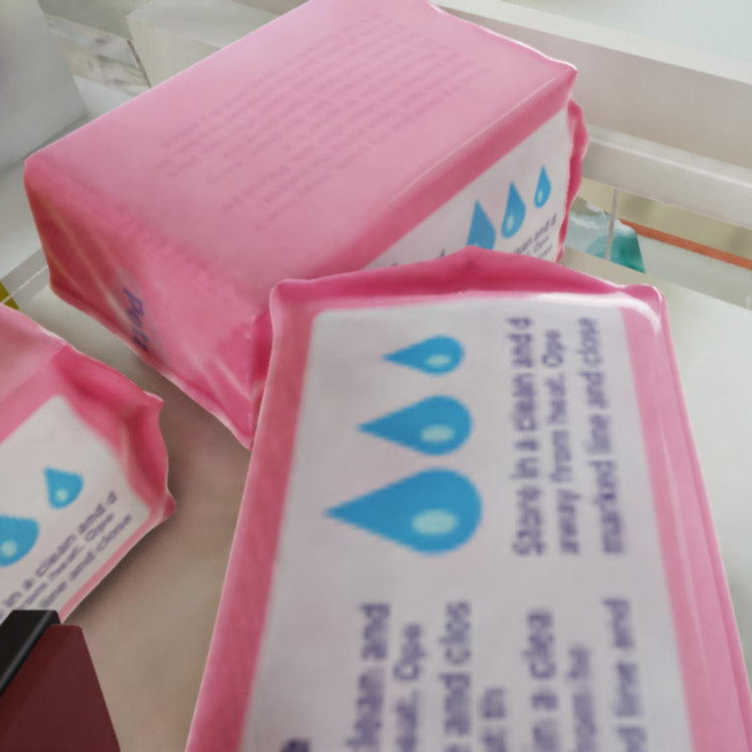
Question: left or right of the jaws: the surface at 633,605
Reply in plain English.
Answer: I'm going with right.

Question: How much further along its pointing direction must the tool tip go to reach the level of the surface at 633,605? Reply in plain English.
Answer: 0.7 centimetres in the pointing direction.

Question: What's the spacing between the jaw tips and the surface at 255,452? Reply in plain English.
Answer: Something like 5.2 centimetres.

